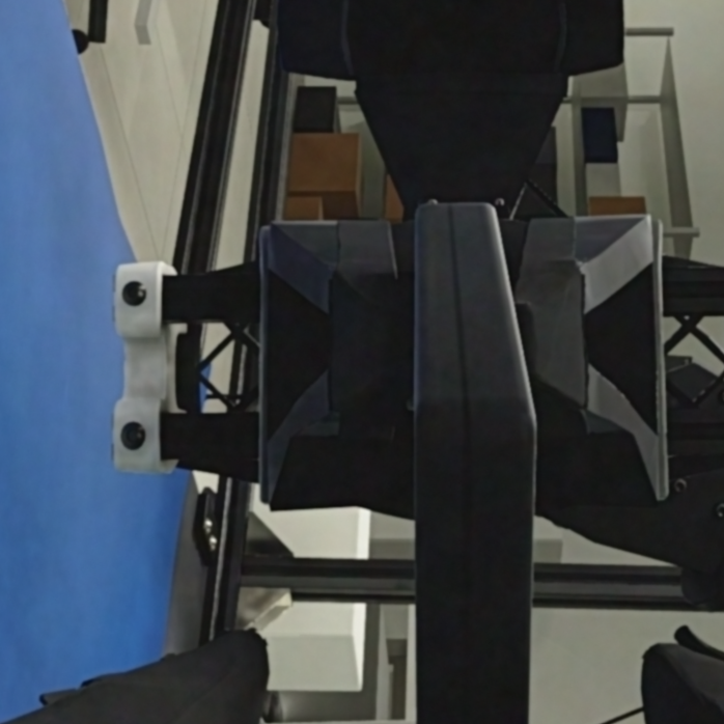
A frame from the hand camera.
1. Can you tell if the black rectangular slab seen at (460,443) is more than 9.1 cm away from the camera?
yep
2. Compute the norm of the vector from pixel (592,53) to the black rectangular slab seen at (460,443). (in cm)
23.4 cm
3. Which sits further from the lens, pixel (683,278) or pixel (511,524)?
pixel (683,278)
